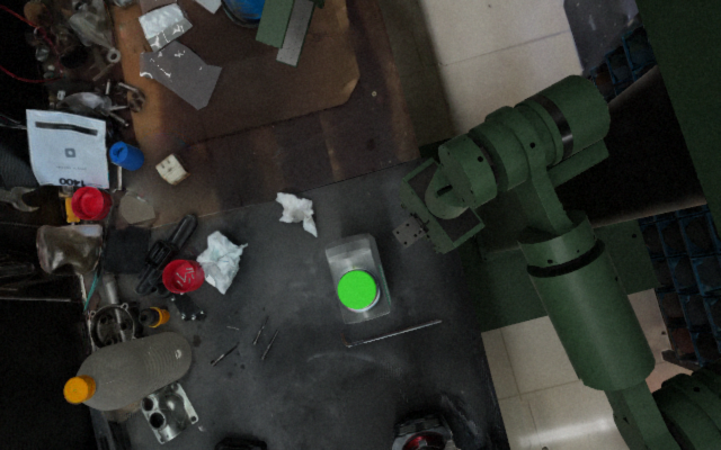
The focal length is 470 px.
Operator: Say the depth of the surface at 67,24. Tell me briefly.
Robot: I'd say 81.2cm.
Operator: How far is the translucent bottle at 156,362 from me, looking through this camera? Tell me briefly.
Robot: It's 62.6cm away.
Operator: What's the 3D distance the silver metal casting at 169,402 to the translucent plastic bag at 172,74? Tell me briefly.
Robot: 52.2cm or so.
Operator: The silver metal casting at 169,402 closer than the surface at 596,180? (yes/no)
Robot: No
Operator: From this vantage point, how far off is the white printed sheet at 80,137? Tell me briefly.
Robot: 72.3cm.
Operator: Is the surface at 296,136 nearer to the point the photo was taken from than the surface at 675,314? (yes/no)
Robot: Yes
